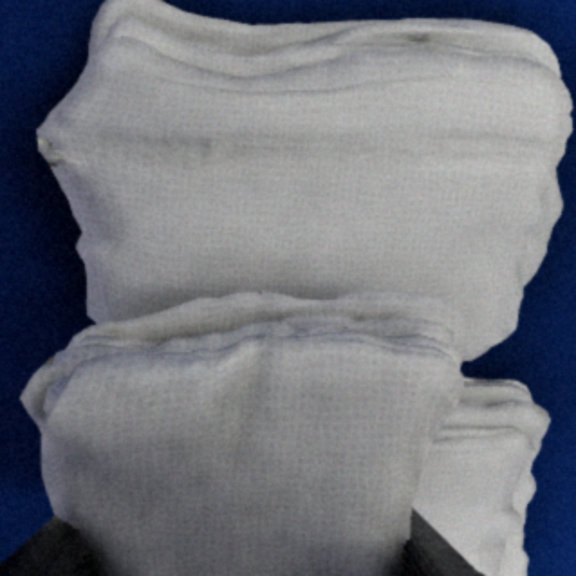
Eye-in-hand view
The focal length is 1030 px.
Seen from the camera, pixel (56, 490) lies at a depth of 0.120 m.
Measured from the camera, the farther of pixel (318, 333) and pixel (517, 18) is pixel (517, 18).
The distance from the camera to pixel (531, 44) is 0.150 m.
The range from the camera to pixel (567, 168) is 0.173 m.
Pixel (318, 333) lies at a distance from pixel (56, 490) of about 0.036 m.
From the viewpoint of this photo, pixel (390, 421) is 0.118 m away.
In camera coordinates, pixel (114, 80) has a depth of 0.147 m.
